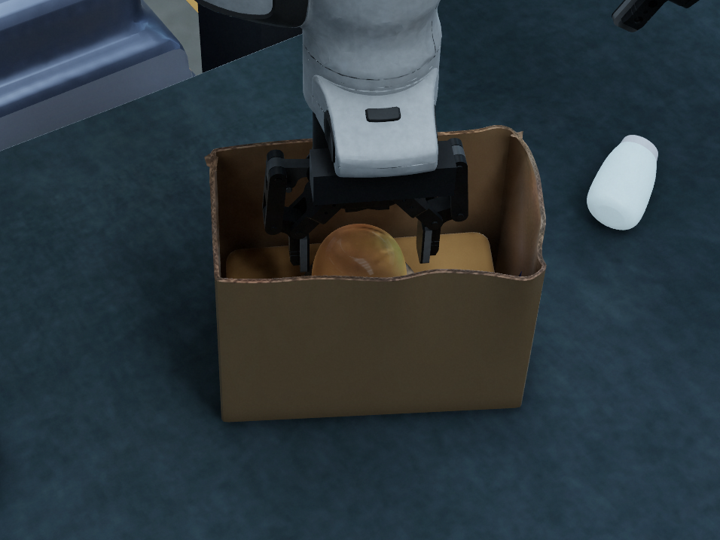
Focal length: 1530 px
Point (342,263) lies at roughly 110.4 centimeters from the camera.
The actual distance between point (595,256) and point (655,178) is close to 11.4 centimeters.
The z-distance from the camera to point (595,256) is 127.6 centimeters.
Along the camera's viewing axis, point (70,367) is 118.4 centimeters out.
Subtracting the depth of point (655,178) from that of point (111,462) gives -21.5 centimeters.
